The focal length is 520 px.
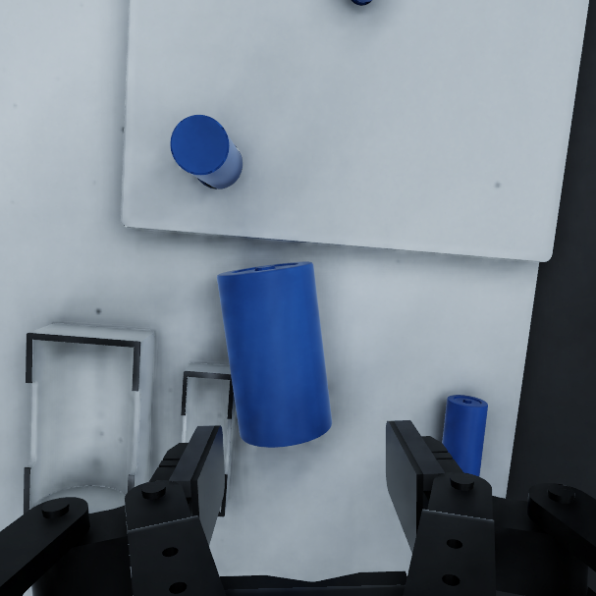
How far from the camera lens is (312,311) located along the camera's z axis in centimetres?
17.3

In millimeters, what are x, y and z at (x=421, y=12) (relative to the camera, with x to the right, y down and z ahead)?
(41, -94, 173)

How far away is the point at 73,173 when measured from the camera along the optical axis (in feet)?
0.626

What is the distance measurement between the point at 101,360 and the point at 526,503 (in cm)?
15.3

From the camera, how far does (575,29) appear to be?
0.174 m

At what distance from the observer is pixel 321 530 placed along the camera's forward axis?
20.9 centimetres

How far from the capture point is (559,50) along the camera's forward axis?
175mm

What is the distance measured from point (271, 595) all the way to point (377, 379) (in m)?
0.127

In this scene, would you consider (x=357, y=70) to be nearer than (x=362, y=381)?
Yes

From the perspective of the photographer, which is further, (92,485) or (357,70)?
(92,485)

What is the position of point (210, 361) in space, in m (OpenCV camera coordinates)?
(-0.033, 0.024, 0.200)

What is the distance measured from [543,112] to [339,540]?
177 mm

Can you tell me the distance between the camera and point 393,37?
0.174 metres

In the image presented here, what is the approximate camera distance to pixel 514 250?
7.20 inches

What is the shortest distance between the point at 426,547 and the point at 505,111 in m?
0.148

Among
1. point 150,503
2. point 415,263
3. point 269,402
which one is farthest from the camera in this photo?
point 415,263

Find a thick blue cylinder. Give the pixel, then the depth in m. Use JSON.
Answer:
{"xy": [260, 310], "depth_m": 0.165}

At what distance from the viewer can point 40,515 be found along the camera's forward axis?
103mm
